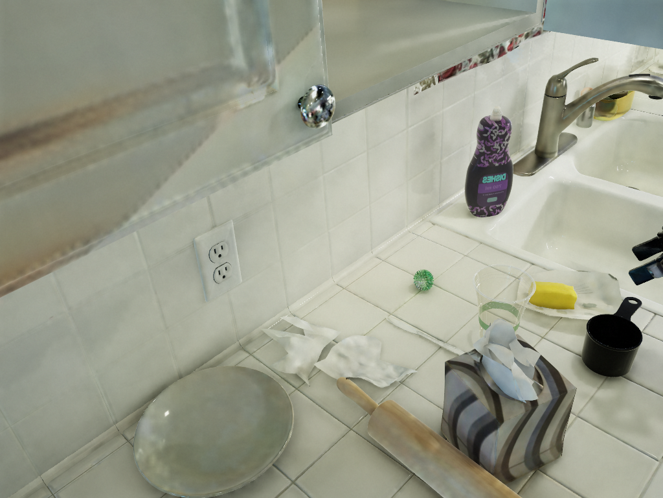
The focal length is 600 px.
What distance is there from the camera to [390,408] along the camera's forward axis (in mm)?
792

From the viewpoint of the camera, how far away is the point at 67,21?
12.53 inches

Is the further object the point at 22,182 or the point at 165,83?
the point at 165,83

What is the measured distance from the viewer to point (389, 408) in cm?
79.2

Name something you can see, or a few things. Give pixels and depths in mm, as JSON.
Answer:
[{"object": "grey-green plate", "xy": [224, 450], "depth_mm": 814}, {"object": "dish soap bottle", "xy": [494, 166], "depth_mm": 1191}, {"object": "wooden rolling pin", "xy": [408, 445], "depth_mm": 752}, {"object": "crumpled white napkin", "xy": [349, 358], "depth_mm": 937}, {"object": "black measuring cup", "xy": [612, 357], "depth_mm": 857}]

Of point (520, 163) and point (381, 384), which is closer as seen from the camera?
point (381, 384)

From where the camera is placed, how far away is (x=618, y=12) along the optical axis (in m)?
0.646

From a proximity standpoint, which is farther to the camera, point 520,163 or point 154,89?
point 520,163

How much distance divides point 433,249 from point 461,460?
52.7cm

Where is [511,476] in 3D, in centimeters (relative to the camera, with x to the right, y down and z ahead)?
(22.5, 28.4, 74.7)

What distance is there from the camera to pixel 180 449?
0.820 meters

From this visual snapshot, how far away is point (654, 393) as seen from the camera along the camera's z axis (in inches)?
33.62

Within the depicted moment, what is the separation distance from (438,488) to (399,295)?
0.408 m

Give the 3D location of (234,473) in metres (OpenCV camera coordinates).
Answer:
(-0.126, 0.292, 0.779)

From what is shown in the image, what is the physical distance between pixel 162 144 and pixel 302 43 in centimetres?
13.3

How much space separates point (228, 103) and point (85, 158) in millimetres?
108

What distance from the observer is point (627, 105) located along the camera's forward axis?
1620 mm

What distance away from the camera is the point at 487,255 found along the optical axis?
115.2cm
